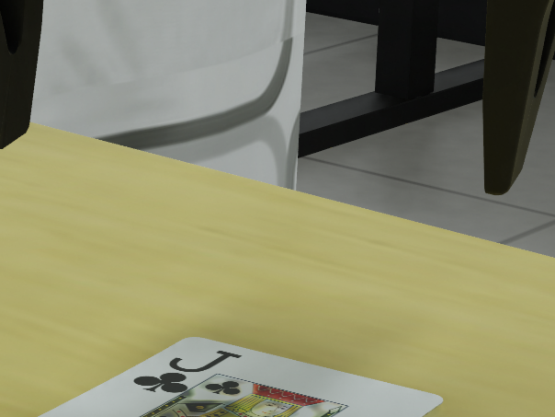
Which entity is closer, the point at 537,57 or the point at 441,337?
the point at 537,57

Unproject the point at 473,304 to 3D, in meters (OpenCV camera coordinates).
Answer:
(0.046, 0.022, 0.595)

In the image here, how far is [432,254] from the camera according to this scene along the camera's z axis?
2.069 feet

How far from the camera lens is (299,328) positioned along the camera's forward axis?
57.3cm

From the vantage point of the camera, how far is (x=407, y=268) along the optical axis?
619mm

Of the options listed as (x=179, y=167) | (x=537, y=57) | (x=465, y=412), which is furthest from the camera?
(x=179, y=167)

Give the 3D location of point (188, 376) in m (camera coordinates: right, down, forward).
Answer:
(-0.019, 0.035, 0.535)

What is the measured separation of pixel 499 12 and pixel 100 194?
30.9 centimetres

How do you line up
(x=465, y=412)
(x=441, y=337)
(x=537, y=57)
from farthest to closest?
(x=441, y=337)
(x=465, y=412)
(x=537, y=57)

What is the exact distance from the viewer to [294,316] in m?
0.581

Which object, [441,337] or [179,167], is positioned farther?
[179,167]

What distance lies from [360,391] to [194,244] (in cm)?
11.1

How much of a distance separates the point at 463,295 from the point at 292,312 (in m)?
0.044

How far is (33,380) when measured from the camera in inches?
21.02

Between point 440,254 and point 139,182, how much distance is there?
9.4 centimetres

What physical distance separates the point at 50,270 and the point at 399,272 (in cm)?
8.4

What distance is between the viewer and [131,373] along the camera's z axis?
1.760ft

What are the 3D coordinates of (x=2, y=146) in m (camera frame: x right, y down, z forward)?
(-0.044, -0.010, 0.411)

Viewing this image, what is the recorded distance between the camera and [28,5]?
0.417m

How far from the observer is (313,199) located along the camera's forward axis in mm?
673

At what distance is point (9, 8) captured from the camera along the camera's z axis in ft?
1.363

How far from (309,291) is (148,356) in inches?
2.39
